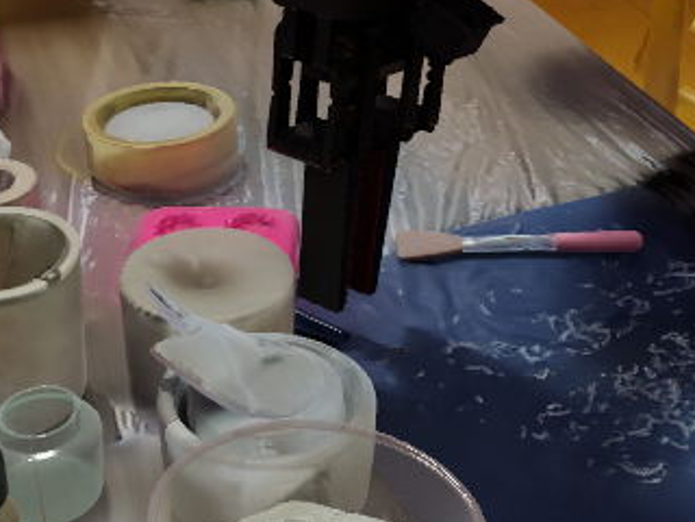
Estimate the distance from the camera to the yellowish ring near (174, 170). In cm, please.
The depth is 73.2 centimeters.
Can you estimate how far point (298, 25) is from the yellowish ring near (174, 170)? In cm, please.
It comes to 22.5 centimeters.
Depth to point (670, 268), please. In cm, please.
Estimated at 68.0 centimeters.
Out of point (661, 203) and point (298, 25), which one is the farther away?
Point (661, 203) is more distant.
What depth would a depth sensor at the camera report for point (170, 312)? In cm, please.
The depth is 50.1 centimeters.
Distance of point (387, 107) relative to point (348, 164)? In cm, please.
approx 4.5 centimeters
